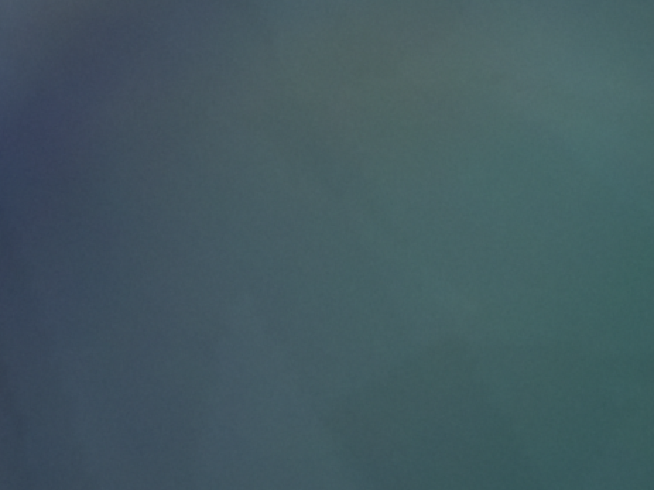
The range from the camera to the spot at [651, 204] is 0.059 m.
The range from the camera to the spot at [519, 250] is 0.060 m.
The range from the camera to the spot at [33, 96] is 0.062 m.
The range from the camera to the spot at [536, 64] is 0.060 m.
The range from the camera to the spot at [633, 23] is 0.060 m.
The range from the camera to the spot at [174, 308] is 0.061 m.
